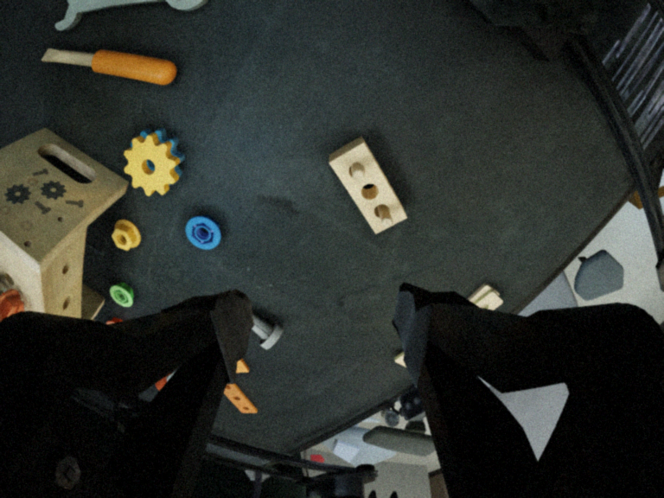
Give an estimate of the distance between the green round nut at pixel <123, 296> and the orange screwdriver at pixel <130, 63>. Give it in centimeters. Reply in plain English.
About 26.7 cm, straight-line.
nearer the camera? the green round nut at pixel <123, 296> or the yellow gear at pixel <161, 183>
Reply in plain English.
The yellow gear is the nearer one.
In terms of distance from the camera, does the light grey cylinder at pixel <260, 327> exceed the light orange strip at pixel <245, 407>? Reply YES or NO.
NO
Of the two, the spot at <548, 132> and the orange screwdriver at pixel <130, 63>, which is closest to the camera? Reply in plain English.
The orange screwdriver at pixel <130, 63>, it seems.
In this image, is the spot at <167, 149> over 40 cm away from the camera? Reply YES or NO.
NO
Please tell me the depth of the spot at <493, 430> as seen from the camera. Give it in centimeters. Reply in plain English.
About 5.4 cm.
